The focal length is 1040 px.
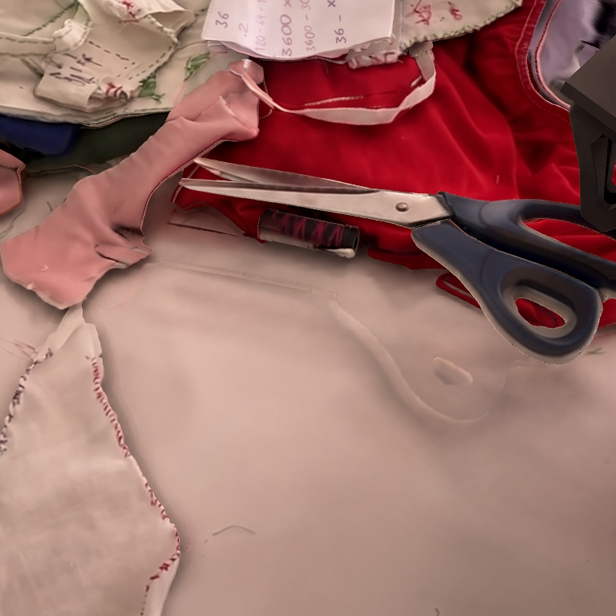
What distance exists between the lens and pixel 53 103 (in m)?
0.59

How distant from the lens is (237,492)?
1.555 ft

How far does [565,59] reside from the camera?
0.62 metres

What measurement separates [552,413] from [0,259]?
0.31 meters

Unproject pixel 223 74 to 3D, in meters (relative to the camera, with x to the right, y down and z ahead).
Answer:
(-0.047, -0.131, 0.581)

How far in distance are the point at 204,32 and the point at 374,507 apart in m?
0.28

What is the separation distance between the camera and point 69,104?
1.917 ft

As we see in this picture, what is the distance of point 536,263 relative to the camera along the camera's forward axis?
1.564ft

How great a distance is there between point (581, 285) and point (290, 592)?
0.19 m

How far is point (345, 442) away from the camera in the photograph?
490mm

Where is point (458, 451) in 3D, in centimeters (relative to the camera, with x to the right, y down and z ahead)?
(7.0, 6.7, 48.5)

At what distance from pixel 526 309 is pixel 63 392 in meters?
0.24

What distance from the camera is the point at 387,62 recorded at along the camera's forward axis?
597 millimetres

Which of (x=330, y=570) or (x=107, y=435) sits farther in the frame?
(x=107, y=435)

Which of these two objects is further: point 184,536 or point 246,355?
point 246,355

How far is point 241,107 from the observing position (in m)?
0.57

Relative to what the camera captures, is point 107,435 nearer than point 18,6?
Yes
